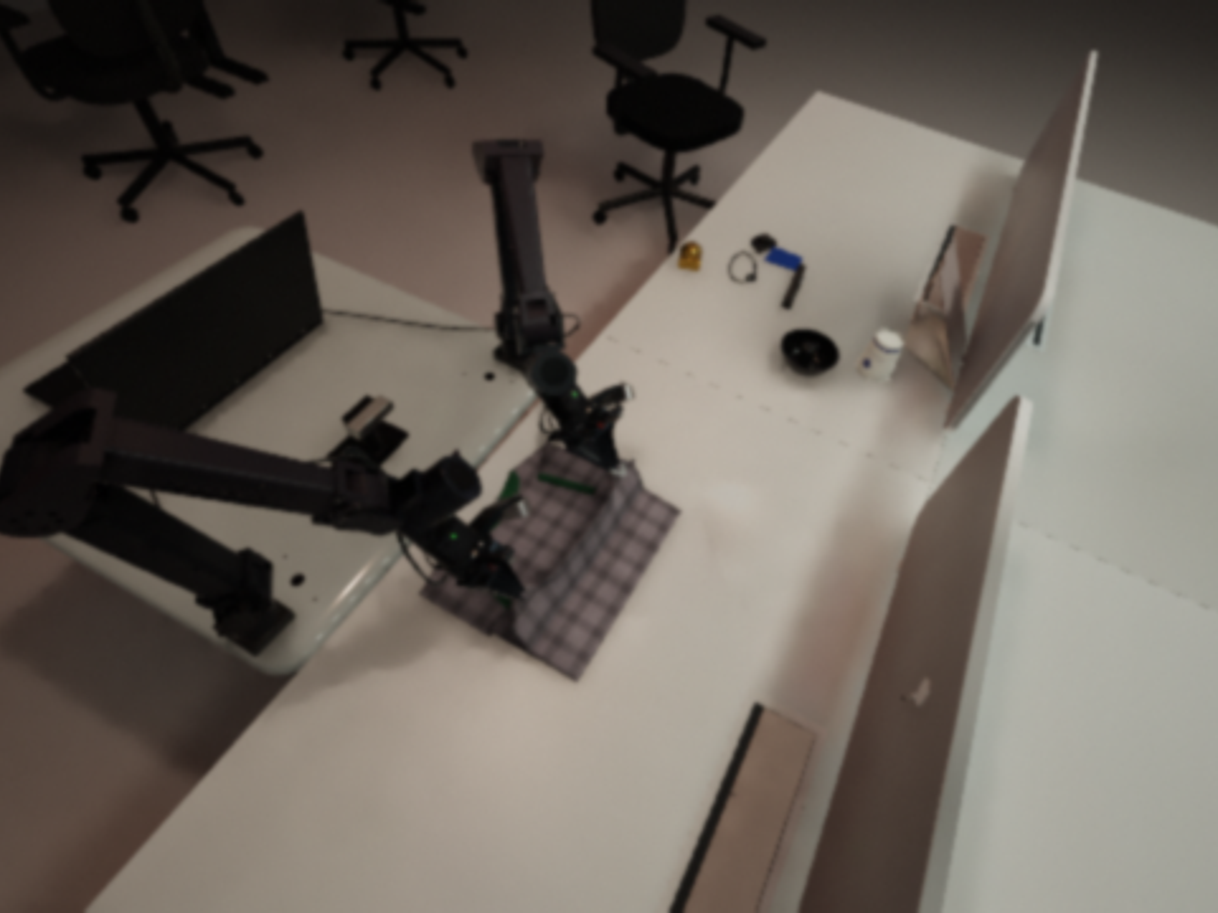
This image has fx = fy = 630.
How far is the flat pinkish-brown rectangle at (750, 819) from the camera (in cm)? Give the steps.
Real span: about 7.6 cm
Opposite edges: (723, 809), (781, 832)
Span in the image = sqrt((781 - 723)^2 + (832 - 809)^2) = 62 px
Depth = focal length * real span / span in the image = 630 * 7.6 / 62 = 77.2 cm
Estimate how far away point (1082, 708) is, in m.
0.92
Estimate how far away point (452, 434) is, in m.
1.08
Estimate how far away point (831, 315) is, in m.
1.39
